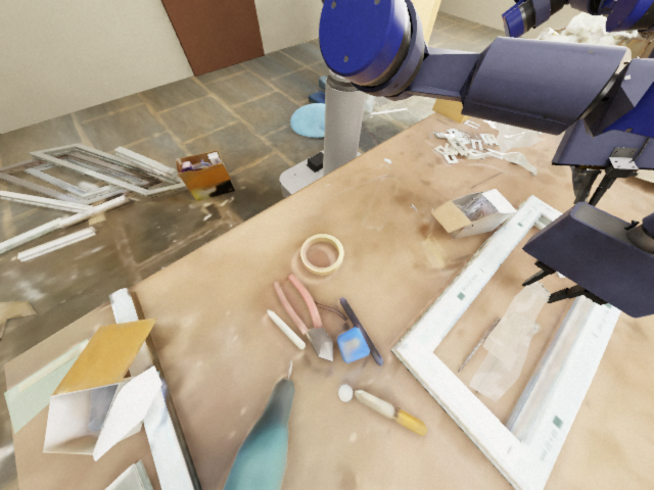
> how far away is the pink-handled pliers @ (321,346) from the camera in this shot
The depth is 38.3 centimeters.
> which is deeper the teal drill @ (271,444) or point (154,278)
Looks like point (154,278).
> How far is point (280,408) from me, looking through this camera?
Looks like 31.3 centimeters.
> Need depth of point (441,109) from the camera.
78.3 centimeters from the camera.
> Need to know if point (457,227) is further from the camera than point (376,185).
no
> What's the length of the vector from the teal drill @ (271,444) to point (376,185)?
Estimated: 59.4 centimeters.
